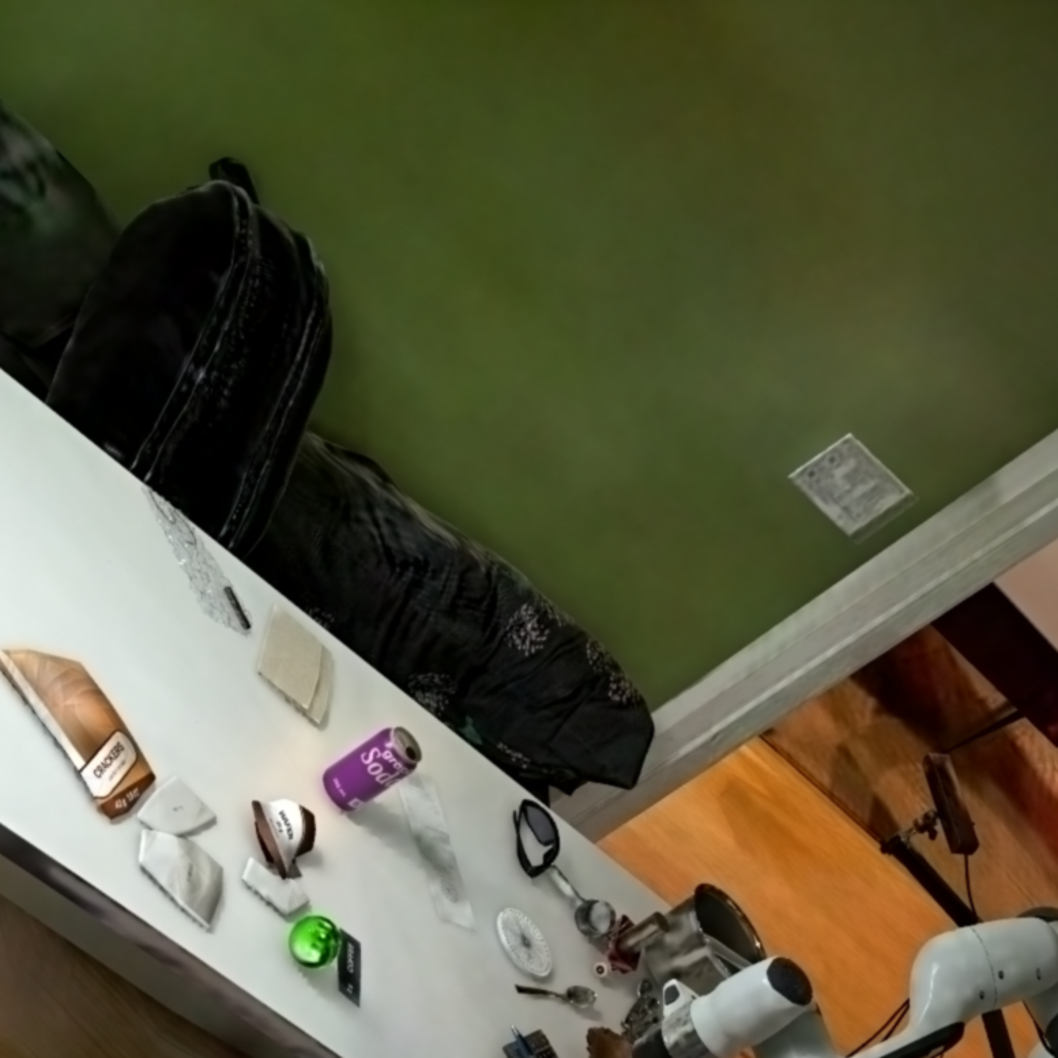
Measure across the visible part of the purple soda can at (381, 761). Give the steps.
Physical span ≈ 13.2 cm
Opposite edges: (329, 797), (415, 738)
Span in the image = sqrt((415 - 329)^2 + (797 - 738)^2) = 104 px
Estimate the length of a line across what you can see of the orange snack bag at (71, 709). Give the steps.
Physical span ≈ 21.5 cm
Opposite edges: (28, 649), (137, 800)
Span in the image = sqrt((137 - 28)^2 + (800 - 649)^2) = 186 px
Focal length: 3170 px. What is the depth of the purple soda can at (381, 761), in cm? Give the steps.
Depth = focal length * physical span / span in the image = 3170 * 13.2 / 104 = 402.3 cm
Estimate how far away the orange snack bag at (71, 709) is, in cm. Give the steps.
Depth = focal length * physical span / span in the image = 3170 * 21.5 / 186 = 366.4 cm
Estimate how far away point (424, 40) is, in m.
4.385
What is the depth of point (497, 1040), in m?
4.039
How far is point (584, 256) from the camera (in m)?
4.613
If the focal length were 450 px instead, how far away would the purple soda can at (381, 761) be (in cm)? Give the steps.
Depth = focal length * physical span / span in the image = 450 * 13.2 / 104 = 57.1 cm
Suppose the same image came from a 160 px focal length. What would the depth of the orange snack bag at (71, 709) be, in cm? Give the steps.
Depth = focal length * physical span / span in the image = 160 * 21.5 / 186 = 18.5 cm
